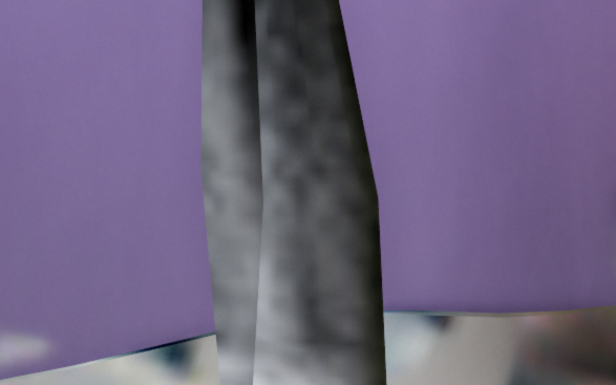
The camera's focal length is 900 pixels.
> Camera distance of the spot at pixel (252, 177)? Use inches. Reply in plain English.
About 4.2in from the camera.
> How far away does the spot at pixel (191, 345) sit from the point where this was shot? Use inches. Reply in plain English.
It's 6.7in away.
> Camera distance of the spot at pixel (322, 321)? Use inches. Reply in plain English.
About 4.1in from the camera.
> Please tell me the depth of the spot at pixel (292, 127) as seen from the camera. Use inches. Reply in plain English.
The spot at pixel (292, 127) sits about 4.0in away.
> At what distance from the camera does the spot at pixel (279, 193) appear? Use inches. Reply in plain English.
The depth is 4.1in.
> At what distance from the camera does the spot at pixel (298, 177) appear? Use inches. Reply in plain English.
Its depth is about 4.0in.
